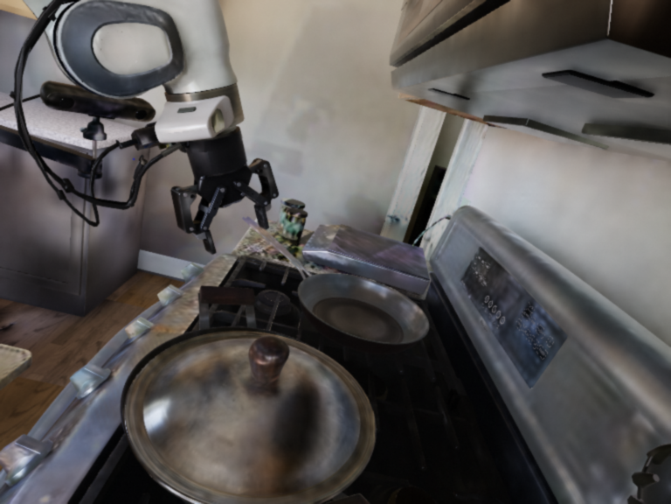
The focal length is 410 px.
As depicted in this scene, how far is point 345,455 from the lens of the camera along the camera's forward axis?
40.9 centimetres

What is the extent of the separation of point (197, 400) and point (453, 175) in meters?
1.313

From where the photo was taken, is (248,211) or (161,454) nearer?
(161,454)

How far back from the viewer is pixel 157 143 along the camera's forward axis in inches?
21.85

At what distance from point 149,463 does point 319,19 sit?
7.602 feet

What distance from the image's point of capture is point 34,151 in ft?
1.439

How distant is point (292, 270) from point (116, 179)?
1.557 meters

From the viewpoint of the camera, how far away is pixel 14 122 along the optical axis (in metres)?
1.767

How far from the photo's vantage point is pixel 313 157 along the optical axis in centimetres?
242.7

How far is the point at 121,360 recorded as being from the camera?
1.899ft

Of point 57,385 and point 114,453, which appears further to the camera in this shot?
point 57,385

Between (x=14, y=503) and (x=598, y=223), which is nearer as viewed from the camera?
(x=14, y=503)

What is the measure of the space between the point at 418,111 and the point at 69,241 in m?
1.947

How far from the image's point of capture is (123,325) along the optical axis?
2148 mm

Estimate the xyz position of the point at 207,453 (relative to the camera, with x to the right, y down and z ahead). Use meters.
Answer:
(-0.113, 0.178, 0.360)

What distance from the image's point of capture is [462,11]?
365 mm

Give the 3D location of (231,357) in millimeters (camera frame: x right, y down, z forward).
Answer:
(-115, 117, 454)
